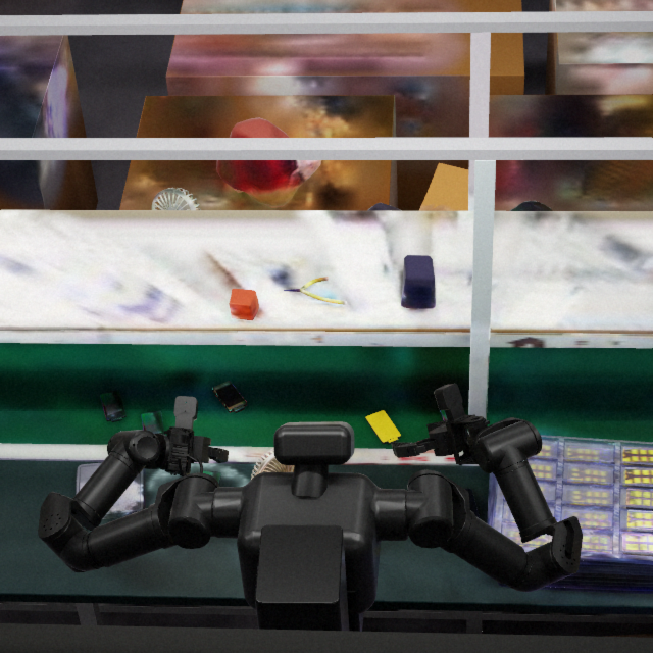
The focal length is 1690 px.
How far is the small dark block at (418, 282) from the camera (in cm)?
375.6
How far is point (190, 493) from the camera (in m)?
3.31
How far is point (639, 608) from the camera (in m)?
3.64
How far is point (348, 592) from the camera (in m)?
3.21
